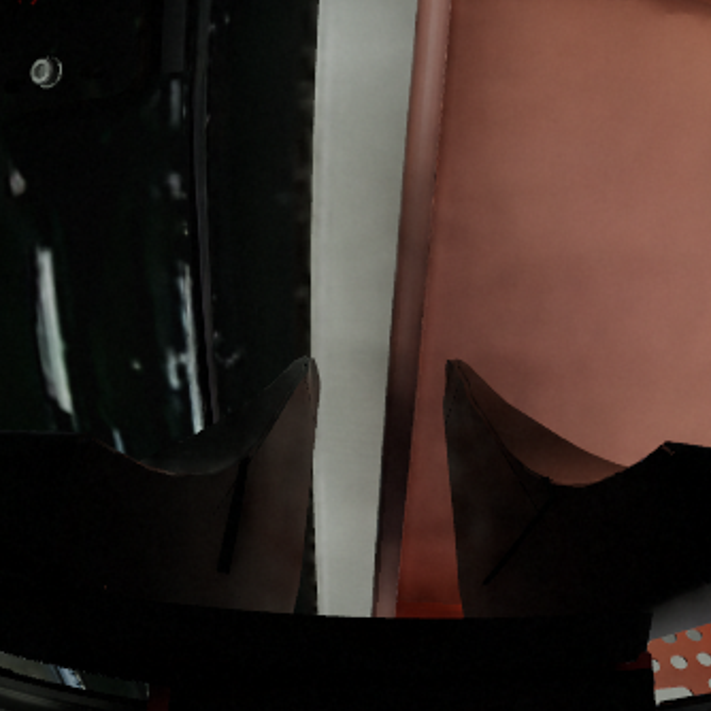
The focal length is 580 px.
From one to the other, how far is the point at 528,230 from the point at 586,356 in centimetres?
5.2

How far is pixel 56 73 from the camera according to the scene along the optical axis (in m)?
0.167

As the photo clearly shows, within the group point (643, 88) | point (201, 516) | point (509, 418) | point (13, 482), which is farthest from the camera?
point (643, 88)

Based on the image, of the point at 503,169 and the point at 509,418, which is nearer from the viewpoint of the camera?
the point at 509,418

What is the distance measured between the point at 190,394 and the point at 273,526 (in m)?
0.134

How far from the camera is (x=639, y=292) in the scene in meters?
0.193

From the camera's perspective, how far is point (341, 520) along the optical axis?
0.792 feet

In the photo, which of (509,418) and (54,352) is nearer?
(509,418)

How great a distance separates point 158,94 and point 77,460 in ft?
0.614

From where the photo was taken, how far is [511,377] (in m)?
0.209

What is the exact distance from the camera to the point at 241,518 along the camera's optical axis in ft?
0.266

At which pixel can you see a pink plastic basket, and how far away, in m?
(588,137), 0.177 m

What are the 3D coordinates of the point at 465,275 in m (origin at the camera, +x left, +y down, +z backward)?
(-0.038, -0.028, -0.198)

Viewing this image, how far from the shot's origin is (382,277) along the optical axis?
205mm

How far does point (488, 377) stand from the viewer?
0.689 ft

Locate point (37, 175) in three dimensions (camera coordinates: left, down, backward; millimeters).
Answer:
(127, -73, -200)

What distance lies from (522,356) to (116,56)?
18.0 cm

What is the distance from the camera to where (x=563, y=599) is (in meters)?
0.057
